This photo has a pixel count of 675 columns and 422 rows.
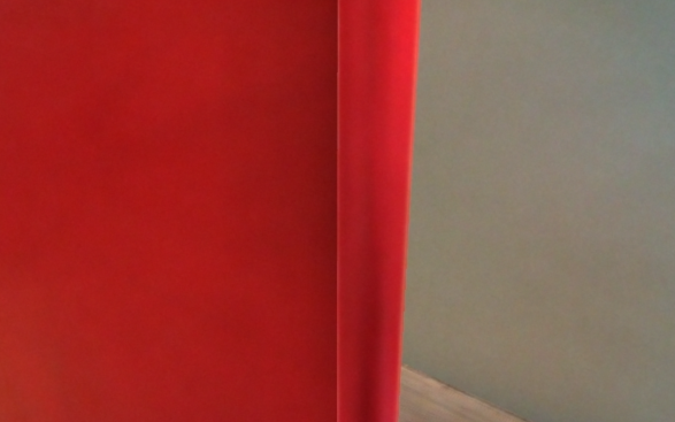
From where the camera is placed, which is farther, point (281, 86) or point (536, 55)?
point (536, 55)

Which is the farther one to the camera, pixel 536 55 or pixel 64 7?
pixel 536 55

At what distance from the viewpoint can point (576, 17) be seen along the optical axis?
46.6 cm

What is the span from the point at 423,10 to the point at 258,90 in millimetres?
470

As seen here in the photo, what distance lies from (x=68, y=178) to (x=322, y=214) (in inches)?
2.80

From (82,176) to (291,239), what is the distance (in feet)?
0.191

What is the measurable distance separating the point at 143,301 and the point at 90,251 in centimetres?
1.9

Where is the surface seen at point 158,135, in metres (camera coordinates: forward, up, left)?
(0.106, 0.013, 0.030)

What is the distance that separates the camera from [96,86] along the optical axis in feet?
0.374

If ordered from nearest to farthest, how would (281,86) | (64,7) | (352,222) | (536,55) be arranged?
(352,222) < (281,86) < (64,7) < (536,55)

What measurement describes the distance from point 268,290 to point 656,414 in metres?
0.478

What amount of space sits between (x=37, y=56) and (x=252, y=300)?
0.067m

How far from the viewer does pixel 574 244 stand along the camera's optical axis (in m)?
0.493

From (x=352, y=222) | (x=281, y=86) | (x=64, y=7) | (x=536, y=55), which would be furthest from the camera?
(x=536, y=55)

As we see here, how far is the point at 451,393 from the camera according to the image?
55.5cm

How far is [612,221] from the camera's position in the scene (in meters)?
0.476

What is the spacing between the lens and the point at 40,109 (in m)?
0.131

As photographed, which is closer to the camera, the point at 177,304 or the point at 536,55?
the point at 177,304

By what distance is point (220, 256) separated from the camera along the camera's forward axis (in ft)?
0.349

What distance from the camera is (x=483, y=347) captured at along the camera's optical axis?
548mm

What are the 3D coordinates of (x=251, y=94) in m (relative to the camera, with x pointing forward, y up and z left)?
(0.089, 0.016, 0.012)

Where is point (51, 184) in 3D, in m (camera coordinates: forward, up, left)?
(0.139, 0.006, 0.063)

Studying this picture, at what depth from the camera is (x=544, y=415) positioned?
529 millimetres
